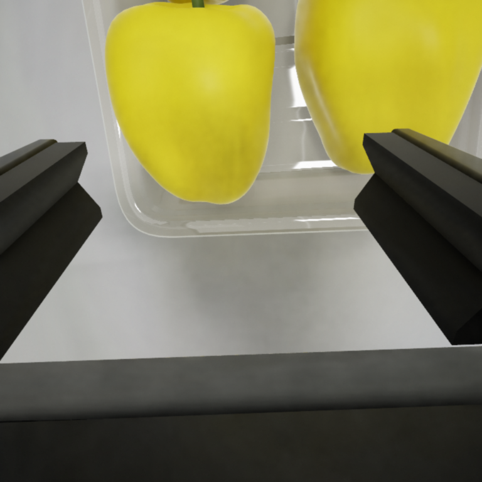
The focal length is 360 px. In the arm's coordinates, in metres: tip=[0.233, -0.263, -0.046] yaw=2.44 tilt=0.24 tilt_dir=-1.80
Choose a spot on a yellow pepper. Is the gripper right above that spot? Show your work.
Yellow pepper: at (198, 76)
Where the gripper would land: (239, 155)
Error right in the image: about -0.013 m
Error up in the image: about 0.027 m
Image right, in the arm's axes = (cos(yaw), sin(yaw)) = (cos(2.44), sin(2.44)) = (-0.764, 0.645)
Image up, in the arm's axes = (-sin(yaw), cos(yaw)) = (-0.645, -0.764)
Move = error right * image right + error up * image up = -0.013 * (-0.764, 0.645) + 0.027 * (-0.645, -0.764) = (-0.007, -0.029) m
New position = tip + move = (0.233, -0.263) + (-0.007, -0.029) = (0.226, -0.292) m
Length of the move = sqrt((-0.007)^2 + (-0.029)^2) = 0.030 m
Lined up (within 0.02 m)? 0.030 >= 0.02, so no
